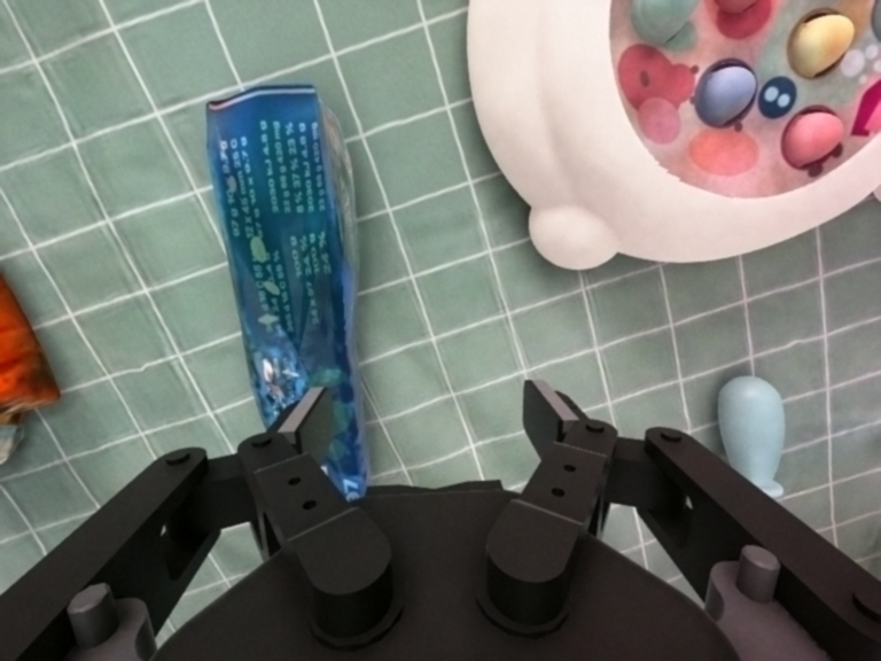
What lateral and vertical jog brings the TCP onto the line toward the spot at (873, 87)? Reply in plain English.

For a straight-on approach to the spot at (873, 87), shift the end effector 191 mm right and 128 mm up.

remaining gripper advance to the blue toy hammer at (750, 402)? Reply in plain English.

The axial distance from the jaws to the blue toy hammer at (750, 402) is 49 mm.

How do I reposition the tool tip sideways and up or down so it's aimed at the spot at (230, 442)? Reply in plain English.

You point straight at the spot at (230, 442) after moving 121 mm left and 56 mm down.

left or right for the blue toy hammer at (750, 402)
Reply in plain English.

To grasp the blue toy hammer at (750, 402), the jaws have to slide right.

How should I move, left or right, to get my gripper in line with the spot at (55, 394)? Reply in plain English.

Relative to my fingers, the spot at (55, 394) is on my left.

